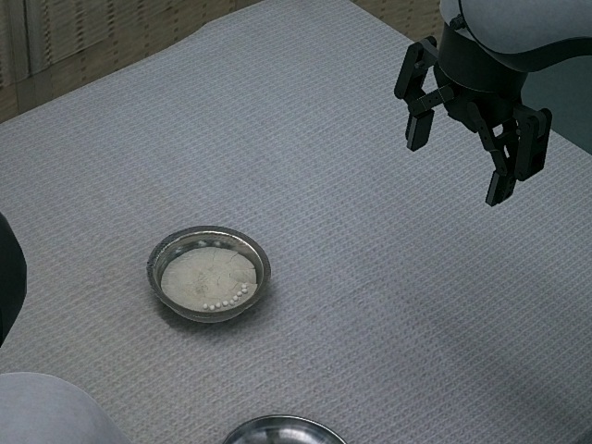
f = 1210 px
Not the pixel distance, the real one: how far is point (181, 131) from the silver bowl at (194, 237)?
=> 23 centimeters
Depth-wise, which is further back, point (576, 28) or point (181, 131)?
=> Point (181, 131)
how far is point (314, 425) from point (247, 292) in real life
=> 18 centimeters
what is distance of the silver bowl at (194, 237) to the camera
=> 134 centimeters
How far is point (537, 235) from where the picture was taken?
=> 145 centimeters
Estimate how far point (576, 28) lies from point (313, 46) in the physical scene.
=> 97 centimeters
